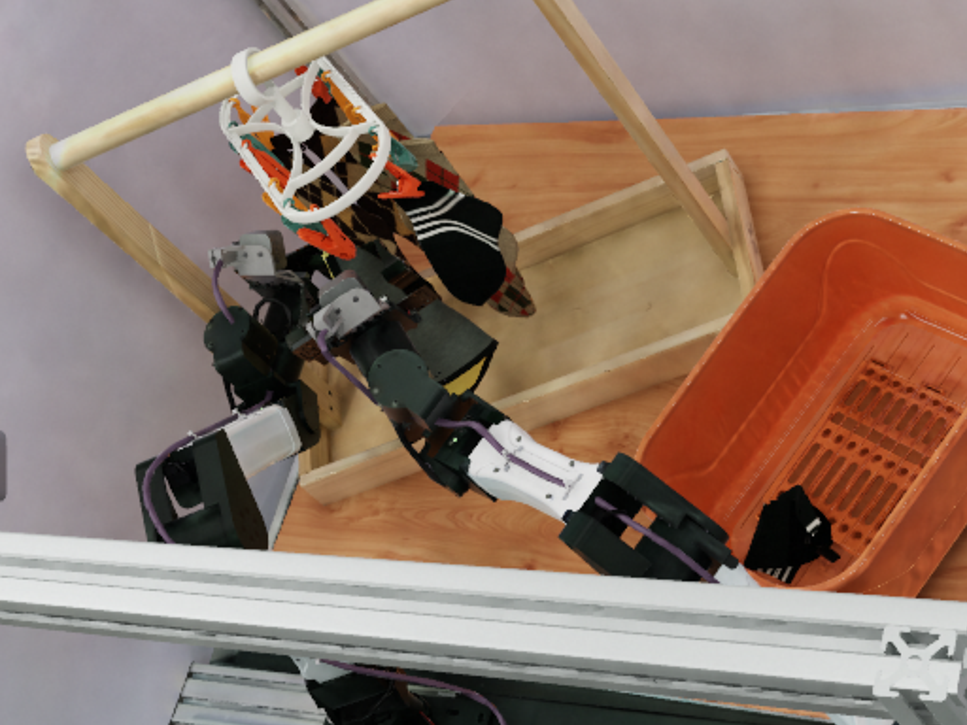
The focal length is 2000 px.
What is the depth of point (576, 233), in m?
2.32
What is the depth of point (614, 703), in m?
2.02
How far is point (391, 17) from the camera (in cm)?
184.3
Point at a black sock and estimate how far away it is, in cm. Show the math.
Position in the image: (771, 546)
Edges: (746, 556), (827, 517)
Size in the image = √((827 - 746)² + (556 - 517)²) = 90 px
Physical size ≈ 9.2 cm
Distance = focal length · physical size / size in the image = 2000 · 9.2 / 90 = 204.4 cm
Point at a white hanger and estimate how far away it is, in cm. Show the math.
Position in the image: (295, 219)
Edges: (262, 184), (360, 97)
Size in the image = √((360 - 262)² + (184 - 97)²) = 131 px
Physical size ≈ 12.6 cm
Distance = focal length · physical size / size in the image = 2000 · 12.6 / 131 = 192.4 cm
